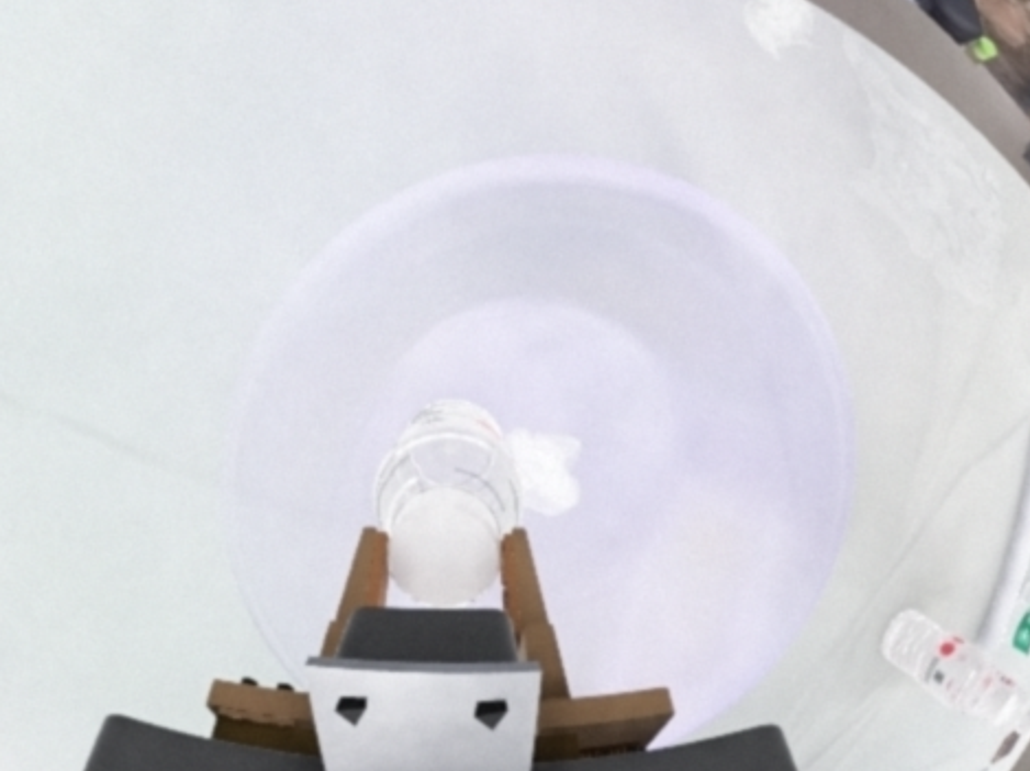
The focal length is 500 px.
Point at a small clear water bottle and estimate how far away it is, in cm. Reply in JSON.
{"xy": [949, 660], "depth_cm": 25.1}
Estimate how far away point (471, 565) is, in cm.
13.6
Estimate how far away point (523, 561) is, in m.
0.128
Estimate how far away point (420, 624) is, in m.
0.063
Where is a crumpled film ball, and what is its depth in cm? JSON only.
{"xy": [550, 488], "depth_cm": 29.0}
